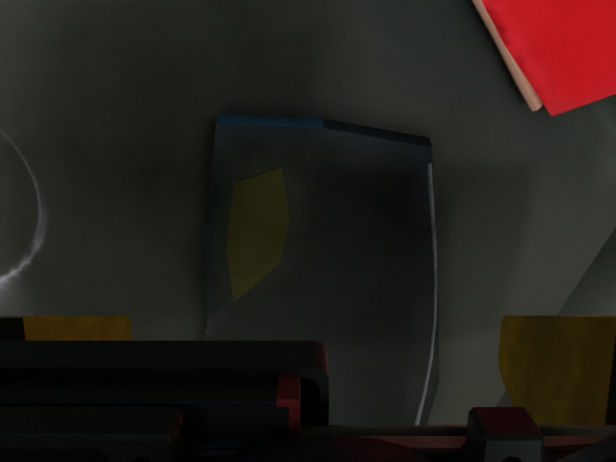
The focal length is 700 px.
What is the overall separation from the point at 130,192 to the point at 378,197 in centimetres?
7.4

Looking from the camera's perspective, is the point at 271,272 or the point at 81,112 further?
the point at 271,272

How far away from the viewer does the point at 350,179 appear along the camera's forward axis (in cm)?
20.0

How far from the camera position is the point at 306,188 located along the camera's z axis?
0.662 ft

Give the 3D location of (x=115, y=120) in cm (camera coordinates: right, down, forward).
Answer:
(-5.4, -3.1, 19.7)

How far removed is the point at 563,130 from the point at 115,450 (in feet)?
0.533

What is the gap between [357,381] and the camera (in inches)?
9.75

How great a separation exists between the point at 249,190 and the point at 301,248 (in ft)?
0.085

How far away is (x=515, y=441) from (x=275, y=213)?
13.8 cm

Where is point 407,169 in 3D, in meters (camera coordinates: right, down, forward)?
(0.028, -0.017, 0.198)

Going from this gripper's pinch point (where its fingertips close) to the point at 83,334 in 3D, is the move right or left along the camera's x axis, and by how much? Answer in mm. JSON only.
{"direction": "left", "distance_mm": 48}

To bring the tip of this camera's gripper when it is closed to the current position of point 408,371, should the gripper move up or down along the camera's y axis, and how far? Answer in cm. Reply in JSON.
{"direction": "down", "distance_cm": 2.1}

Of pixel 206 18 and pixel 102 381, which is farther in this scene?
pixel 206 18

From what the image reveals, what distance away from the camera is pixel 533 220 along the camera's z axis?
0.708 ft

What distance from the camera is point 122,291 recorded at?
23.2 cm

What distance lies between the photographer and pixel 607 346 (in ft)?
0.396

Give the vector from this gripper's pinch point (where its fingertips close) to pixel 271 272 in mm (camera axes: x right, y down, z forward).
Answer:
(-13, -15, 41)

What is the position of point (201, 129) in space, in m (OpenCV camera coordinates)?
(-0.030, -0.029, 0.198)

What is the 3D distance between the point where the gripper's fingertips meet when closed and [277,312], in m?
0.051

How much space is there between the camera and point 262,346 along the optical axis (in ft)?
0.306

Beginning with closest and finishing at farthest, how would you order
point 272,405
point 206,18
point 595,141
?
point 272,405 < point 206,18 < point 595,141

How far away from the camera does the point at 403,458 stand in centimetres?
8.0

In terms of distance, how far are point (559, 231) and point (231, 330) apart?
0.360ft

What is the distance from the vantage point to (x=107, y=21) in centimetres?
18.1

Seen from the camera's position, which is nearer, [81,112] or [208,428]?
[208,428]

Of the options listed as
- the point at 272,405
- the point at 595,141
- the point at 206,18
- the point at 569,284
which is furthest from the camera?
the point at 569,284

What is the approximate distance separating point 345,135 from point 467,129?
0.035 metres
